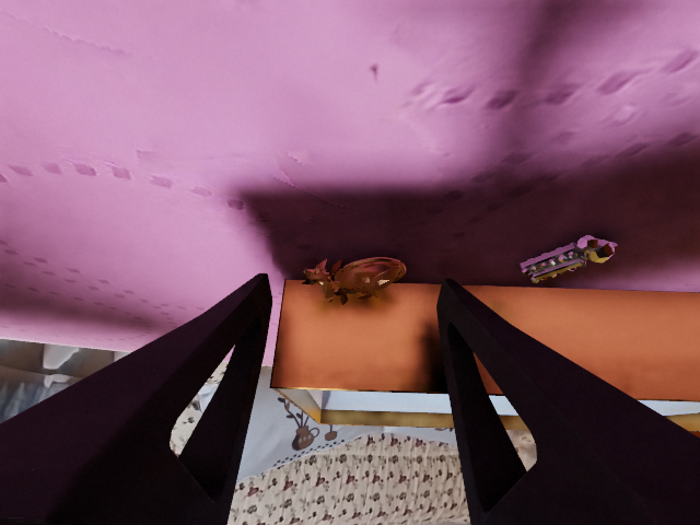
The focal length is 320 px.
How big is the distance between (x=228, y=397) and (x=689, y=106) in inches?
4.89

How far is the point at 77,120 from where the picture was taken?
0.07 m

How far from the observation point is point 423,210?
3.52 inches

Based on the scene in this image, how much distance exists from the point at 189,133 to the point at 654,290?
0.570 feet

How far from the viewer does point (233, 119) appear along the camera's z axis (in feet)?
0.21

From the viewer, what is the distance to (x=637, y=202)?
84 millimetres

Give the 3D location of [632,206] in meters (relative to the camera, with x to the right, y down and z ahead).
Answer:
(0.075, -0.015, 0.085)

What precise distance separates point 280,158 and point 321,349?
0.231 ft

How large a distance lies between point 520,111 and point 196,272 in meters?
0.12

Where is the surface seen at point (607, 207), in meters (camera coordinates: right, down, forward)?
(0.069, -0.015, 0.086)

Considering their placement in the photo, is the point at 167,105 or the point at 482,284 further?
the point at 482,284

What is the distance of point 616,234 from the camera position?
9.7 cm

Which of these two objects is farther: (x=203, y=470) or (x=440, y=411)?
(x=440, y=411)

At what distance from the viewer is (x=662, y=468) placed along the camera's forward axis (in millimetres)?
41

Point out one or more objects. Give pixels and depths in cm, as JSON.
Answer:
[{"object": "small crystal earring", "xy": [556, 266], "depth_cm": 10.6}]

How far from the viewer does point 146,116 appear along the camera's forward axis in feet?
0.21

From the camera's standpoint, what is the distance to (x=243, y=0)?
0.156 feet
